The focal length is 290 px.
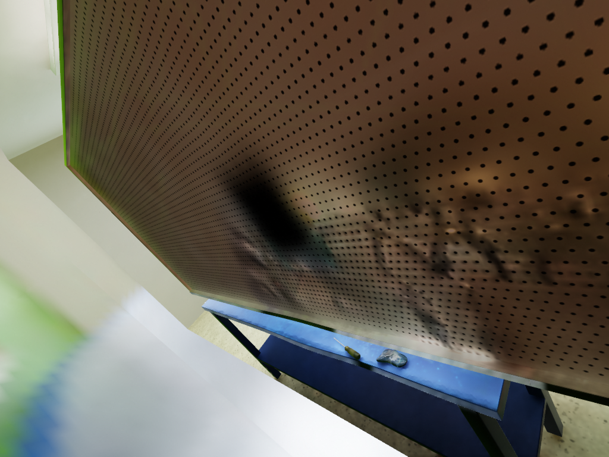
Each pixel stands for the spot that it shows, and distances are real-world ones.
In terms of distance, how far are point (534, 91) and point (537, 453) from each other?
115.1 centimetres

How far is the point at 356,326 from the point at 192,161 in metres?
0.574

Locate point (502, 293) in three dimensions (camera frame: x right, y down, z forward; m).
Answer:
(0.275, 0.090, 0.402)

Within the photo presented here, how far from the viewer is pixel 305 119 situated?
402 millimetres

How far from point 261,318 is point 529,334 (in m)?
1.091

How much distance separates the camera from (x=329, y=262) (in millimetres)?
616

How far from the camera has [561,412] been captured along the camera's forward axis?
112.1 cm

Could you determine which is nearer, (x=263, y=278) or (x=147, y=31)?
(x=147, y=31)

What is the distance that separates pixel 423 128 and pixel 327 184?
0.176 m

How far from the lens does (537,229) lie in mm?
316

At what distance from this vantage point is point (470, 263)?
401 millimetres

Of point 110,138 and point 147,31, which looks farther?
point 110,138

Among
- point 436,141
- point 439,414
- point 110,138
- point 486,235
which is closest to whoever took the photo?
point 436,141

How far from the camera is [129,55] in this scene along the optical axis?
543 millimetres

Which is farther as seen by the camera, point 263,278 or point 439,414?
point 439,414

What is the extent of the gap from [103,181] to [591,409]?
2.155 metres

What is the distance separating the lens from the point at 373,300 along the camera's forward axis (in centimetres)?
61.7

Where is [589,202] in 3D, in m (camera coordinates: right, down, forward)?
(0.266, -0.025, 0.272)

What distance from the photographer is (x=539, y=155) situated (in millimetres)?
270

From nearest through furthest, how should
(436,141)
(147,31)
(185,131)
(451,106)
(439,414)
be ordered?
1. (451,106)
2. (436,141)
3. (147,31)
4. (185,131)
5. (439,414)

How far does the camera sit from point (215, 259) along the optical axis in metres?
1.083

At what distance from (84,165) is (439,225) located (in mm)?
1487

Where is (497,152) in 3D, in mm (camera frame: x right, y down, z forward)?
(192, -76, 289)
